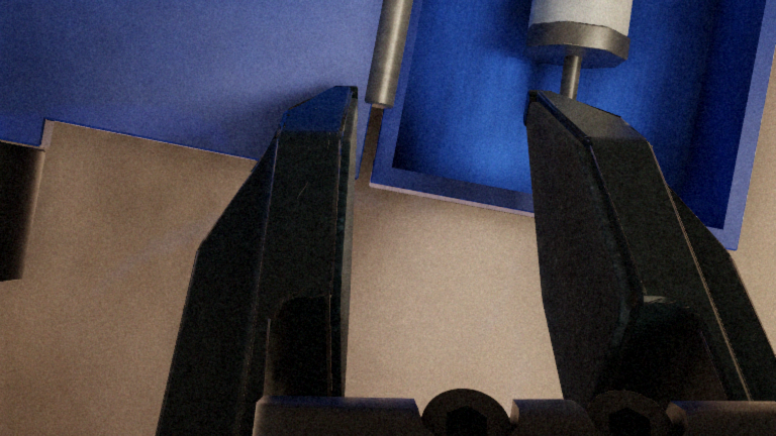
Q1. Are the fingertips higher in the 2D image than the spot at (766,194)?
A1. Yes.

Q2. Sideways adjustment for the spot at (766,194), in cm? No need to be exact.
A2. 7 centimeters right.

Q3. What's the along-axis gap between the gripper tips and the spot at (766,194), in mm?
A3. About 17 millimeters.

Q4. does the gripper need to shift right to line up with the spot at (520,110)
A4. Yes.

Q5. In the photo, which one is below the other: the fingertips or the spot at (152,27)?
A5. The fingertips.

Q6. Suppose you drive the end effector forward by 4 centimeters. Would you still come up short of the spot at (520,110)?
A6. No.

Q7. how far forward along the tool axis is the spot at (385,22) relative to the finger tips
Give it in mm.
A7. About 10 millimeters.

